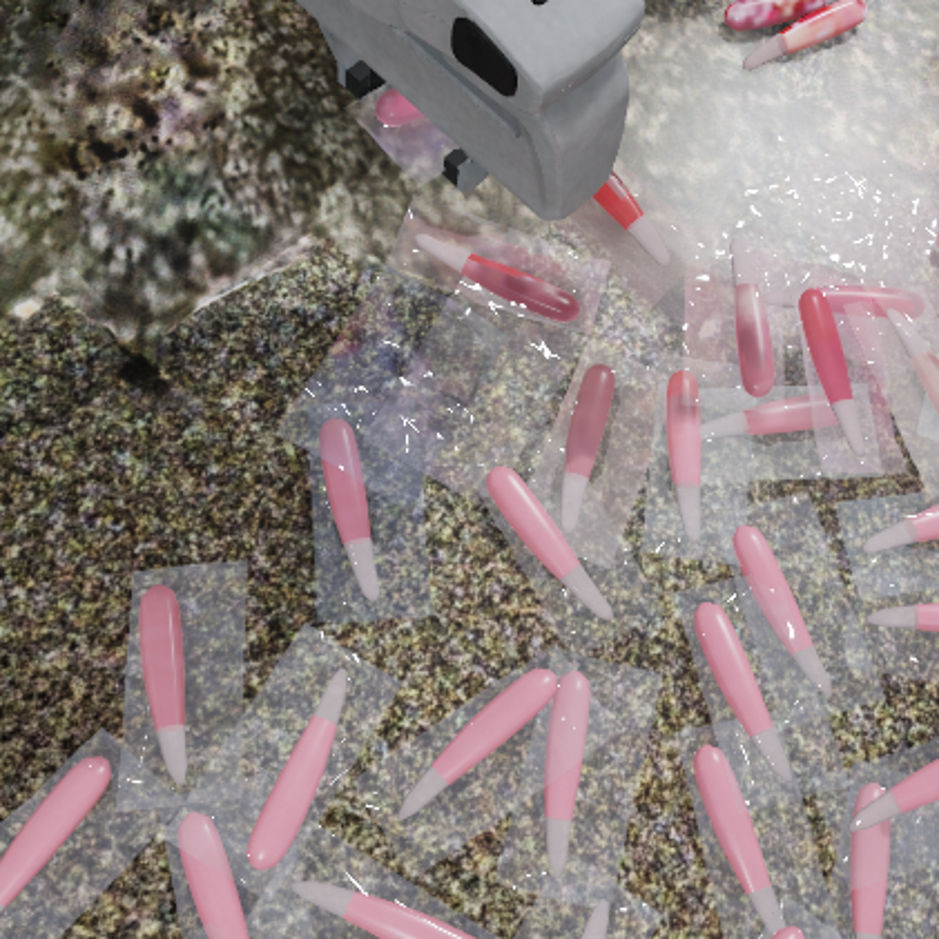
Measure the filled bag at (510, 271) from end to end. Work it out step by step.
True size ≈ 11.7 cm
Endpoints: (399, 232), (599, 302)
Size in the image = √((599 − 399)² + (302 − 232)²) = 212 px
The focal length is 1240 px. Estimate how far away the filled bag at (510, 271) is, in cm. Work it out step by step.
Depth = focal length × true size / size in the image = 1240 × 11.7 / 212 = 68.4 cm
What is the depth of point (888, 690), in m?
0.663
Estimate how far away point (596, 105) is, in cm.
49.2
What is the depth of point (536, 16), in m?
0.453
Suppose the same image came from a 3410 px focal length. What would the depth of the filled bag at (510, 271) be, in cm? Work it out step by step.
Depth = focal length × true size / size in the image = 3410 × 11.7 / 212 = 188.2 cm
